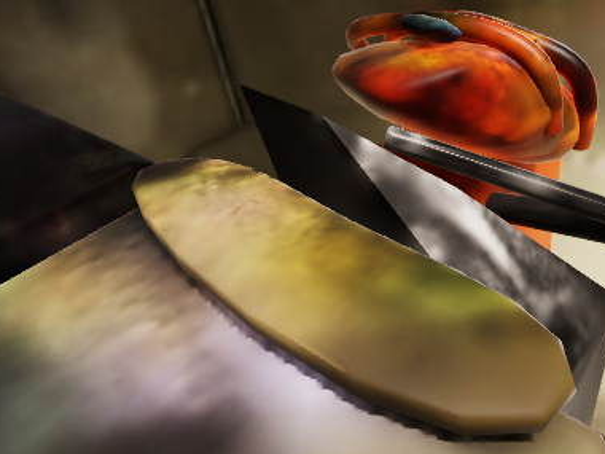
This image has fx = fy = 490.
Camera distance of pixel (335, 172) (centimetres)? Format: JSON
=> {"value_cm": 13.1}
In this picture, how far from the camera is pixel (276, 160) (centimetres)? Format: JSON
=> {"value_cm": 15.0}
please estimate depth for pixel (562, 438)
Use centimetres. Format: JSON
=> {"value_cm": 6.0}
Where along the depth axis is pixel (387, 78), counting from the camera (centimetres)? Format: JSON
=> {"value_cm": 13.5}
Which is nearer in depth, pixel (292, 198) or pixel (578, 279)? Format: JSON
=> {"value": "pixel (292, 198)"}
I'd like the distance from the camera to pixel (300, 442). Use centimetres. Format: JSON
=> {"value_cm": 6.7}
